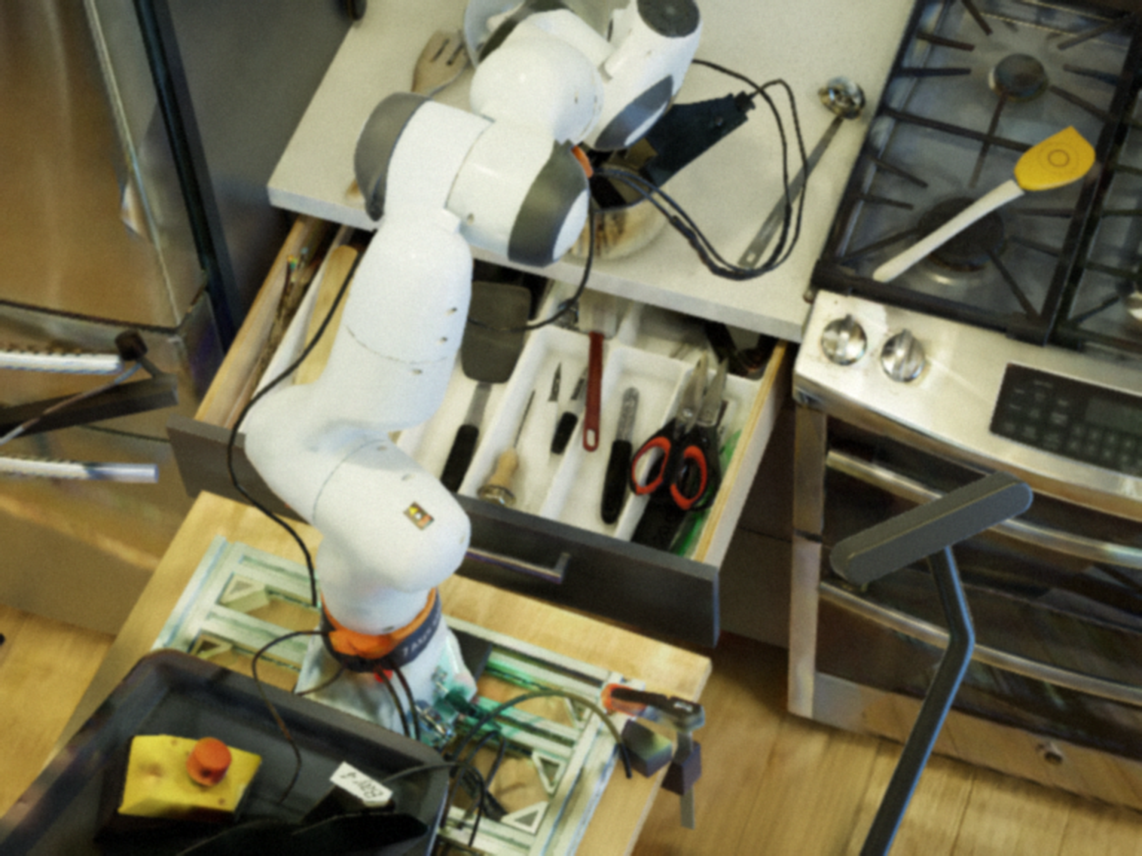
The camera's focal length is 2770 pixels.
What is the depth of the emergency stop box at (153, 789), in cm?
282.6
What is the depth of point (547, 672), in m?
2.914
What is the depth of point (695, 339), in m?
3.337
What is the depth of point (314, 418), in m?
2.562
